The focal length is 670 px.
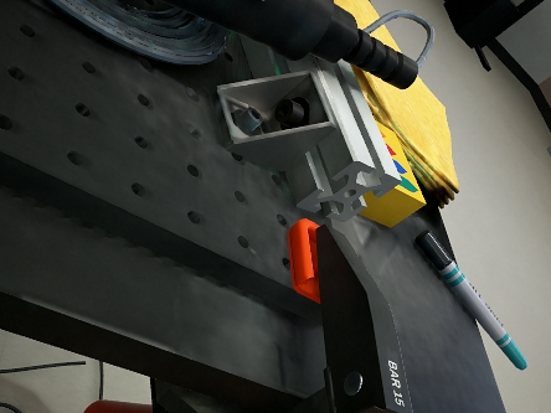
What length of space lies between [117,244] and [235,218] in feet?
0.18

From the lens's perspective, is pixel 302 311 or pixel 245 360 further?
pixel 302 311

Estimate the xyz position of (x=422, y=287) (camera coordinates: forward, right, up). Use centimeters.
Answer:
(40.9, 9.0, -5.0)

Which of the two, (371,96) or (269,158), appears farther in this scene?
(371,96)

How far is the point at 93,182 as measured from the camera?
0.769 feet

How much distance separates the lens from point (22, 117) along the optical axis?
228mm

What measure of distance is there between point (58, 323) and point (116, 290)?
2.3 centimetres

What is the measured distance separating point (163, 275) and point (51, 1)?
116mm

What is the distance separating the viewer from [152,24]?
1.009ft

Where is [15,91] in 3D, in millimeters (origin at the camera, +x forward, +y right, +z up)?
(232, -87, 39)

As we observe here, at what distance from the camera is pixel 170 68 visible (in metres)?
0.31

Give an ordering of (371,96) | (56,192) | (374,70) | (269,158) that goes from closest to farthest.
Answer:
(56,192), (269,158), (374,70), (371,96)

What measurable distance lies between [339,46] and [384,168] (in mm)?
63

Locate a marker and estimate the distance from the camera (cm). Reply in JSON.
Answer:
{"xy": [423, 238], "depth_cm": 43.0}

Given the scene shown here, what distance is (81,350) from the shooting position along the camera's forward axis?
0.23 metres

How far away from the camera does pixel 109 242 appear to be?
0.797 feet

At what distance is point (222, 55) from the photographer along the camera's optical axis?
0.36 m

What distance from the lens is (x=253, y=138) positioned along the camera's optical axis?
0.31m
